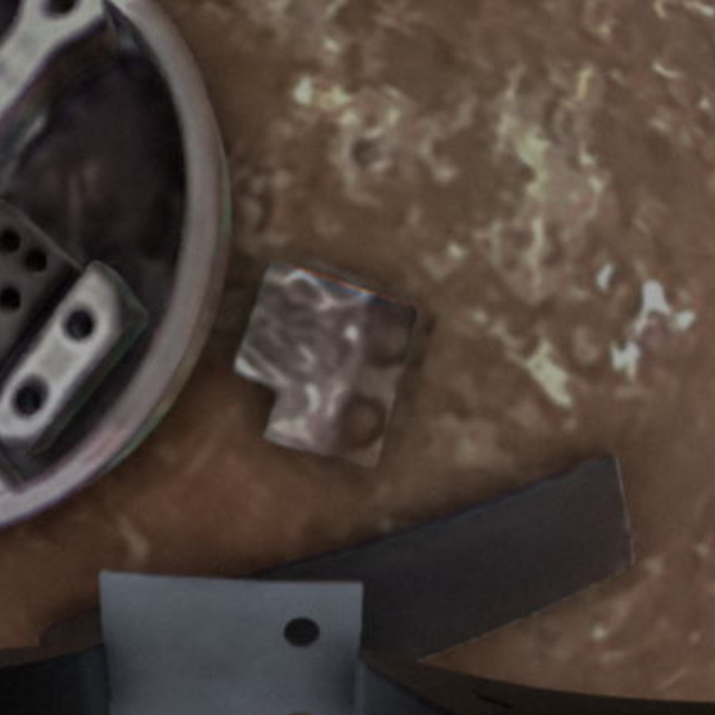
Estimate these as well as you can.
### Quick one: depth of the small square plate seen at (165, 672)?
1) 0.16 metres 2) 0.06 metres 3) 0.09 metres
3)

### I need to know: is pixel (367, 525) nearer the camera than pixel (429, 668) is?
1) Yes 2) No
2)

### Distance between the small square plate seen at (165, 672) and pixel (559, 441) please
1) 0.07 metres 2) 0.10 metres
2)

### So how far is pixel (577, 428) from pixel (278, 110)?
1) 0.22 metres 2) 0.11 metres
2)

### What is the distance between the camera and pixel (278, 110)?
1) 0.07 metres 2) 0.58 metres 3) 0.29 metres 4) 0.14 metres
4)

### depth from camera for pixel (387, 690)
1) 0.04 metres 2) 0.07 metres 3) 0.02 metres
2)

